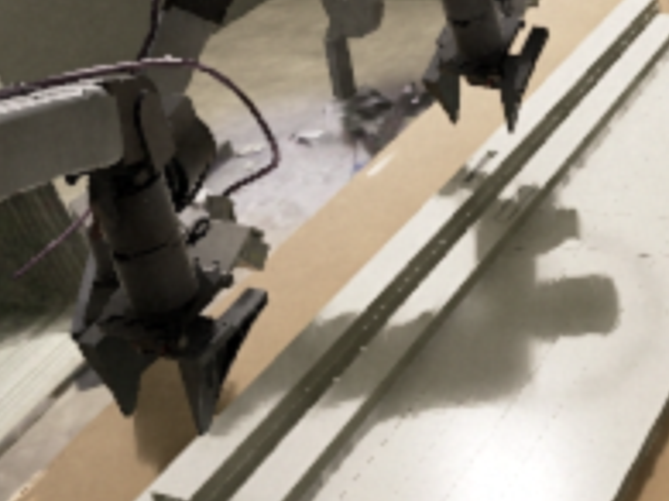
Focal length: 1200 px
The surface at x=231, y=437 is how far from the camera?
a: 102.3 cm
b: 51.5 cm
a
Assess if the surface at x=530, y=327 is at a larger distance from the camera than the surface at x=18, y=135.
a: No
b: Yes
b
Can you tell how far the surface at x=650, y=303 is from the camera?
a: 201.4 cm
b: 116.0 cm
b
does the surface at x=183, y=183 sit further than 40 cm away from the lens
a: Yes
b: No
a
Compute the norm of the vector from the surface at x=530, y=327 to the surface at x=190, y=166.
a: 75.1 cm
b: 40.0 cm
b
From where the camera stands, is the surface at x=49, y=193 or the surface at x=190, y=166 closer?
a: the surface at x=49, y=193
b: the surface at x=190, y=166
b
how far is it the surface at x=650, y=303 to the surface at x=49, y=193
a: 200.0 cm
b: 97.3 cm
a
